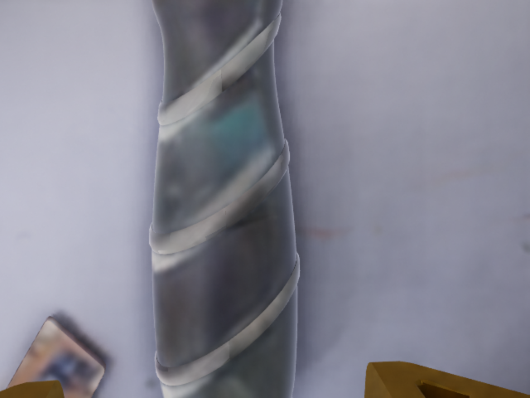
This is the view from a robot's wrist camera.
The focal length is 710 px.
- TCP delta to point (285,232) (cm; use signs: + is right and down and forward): 1, -1, 3
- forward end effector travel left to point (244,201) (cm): 3
